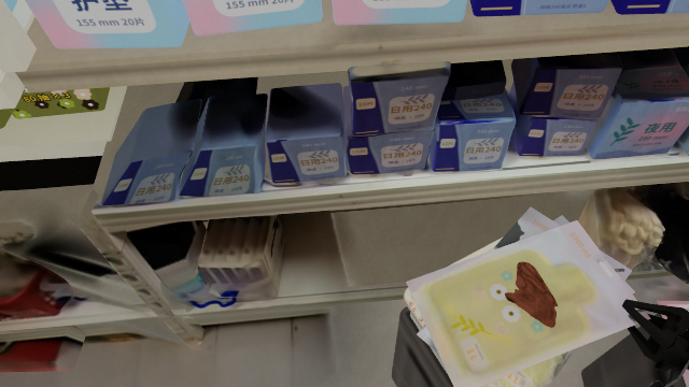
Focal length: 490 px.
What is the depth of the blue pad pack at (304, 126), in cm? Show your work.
True size: about 15.4 cm
Edge pixels: (302, 86), (308, 181)
Size in the image = sqrt((308 - 302)^2 + (181 - 86)^2) = 95 px
Distance from the camera = focal length * true size / size in the image = 490 * 15.4 / 95 = 79.4 cm
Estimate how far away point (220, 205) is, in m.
0.819
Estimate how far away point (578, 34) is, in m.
0.635
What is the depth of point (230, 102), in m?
0.768
